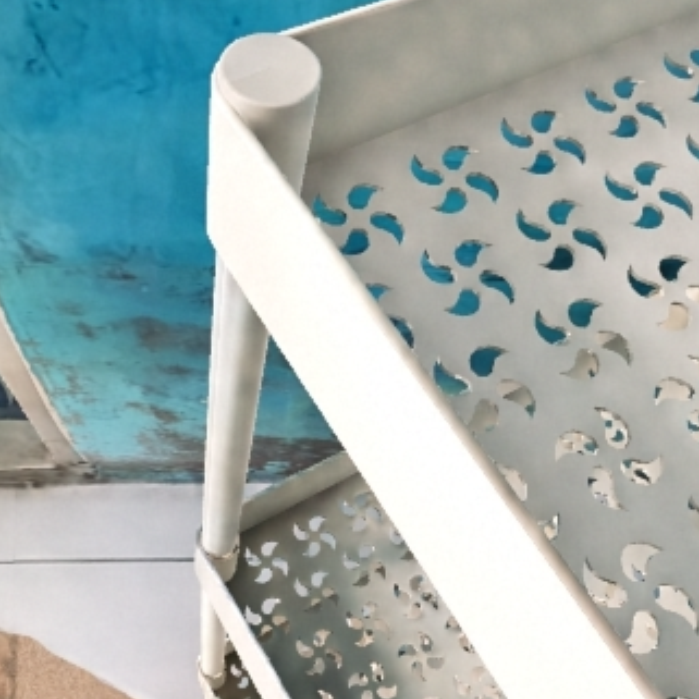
From this vantage point, how far off is pixel [181, 532]? I'd estimate 97.6 cm.
Depth of pixel [464, 299] minus depth of the white perforated shelf located at [586, 29]? Something like 41.9 cm.
Is pixel [565, 390] or pixel [57, 253] the nearer one? I'd say pixel [565, 390].
Pixel [38, 451] is how far from the camera? 95.2 cm from the camera.
What's the camera depth reading for pixel [271, 210]? Roughly 15.6 cm.
How far are pixel [57, 253] and the white perforated shelf located at [586, 29] from each other? approx 41.6 cm
